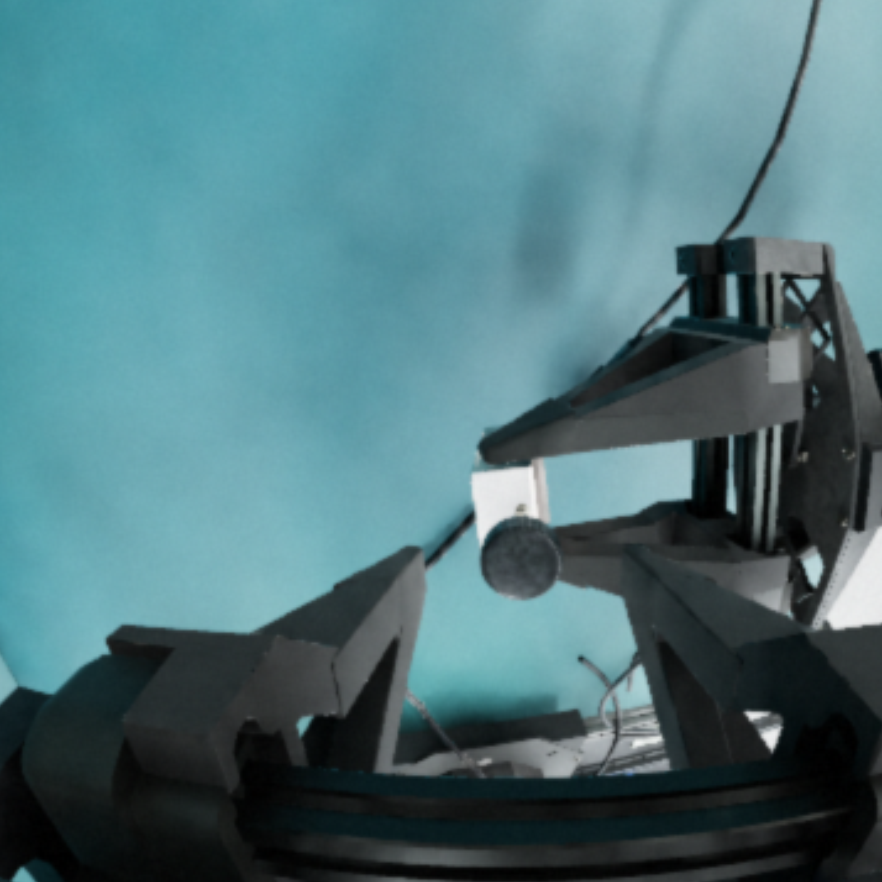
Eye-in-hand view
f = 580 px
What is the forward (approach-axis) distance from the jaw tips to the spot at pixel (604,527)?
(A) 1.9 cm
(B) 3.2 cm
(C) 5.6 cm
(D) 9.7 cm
(C)

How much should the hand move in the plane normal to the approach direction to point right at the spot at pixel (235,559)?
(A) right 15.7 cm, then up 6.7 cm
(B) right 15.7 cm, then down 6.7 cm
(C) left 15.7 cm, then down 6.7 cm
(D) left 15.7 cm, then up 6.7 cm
(C)

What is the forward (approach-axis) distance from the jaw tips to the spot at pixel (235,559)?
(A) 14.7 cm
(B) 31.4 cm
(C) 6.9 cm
(A)

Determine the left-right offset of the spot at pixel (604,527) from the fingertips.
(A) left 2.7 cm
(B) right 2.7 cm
(B)

